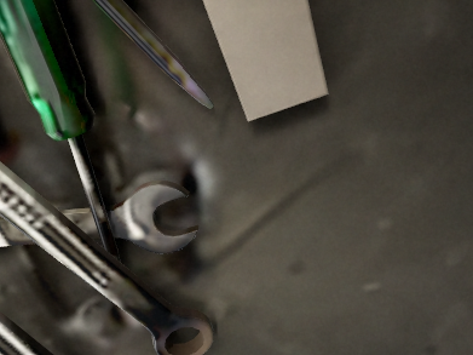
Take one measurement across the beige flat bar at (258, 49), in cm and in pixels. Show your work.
True size ≈ 2.7 cm
Edge pixels: (225, 61), (314, 31)
Apparent size = √((314 - 225)² + (61 - 31)²) = 94 px
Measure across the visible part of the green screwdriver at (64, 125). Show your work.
True size ≈ 1.6 cm
Edge pixels: (46, 133), (94, 112)
Apparent size = √((94 - 46)² + (133 - 112)²) = 52 px
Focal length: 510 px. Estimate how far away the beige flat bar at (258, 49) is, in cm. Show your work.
Distance from the camera = focal length · true size / apparent size = 510 · 2.7 / 94 = 14.6 cm
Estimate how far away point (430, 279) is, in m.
0.196
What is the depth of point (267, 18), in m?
0.147
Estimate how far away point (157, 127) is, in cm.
17.2
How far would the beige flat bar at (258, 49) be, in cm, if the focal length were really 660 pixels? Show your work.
Distance from the camera = focal length · true size / apparent size = 660 · 2.7 / 94 = 19.0 cm
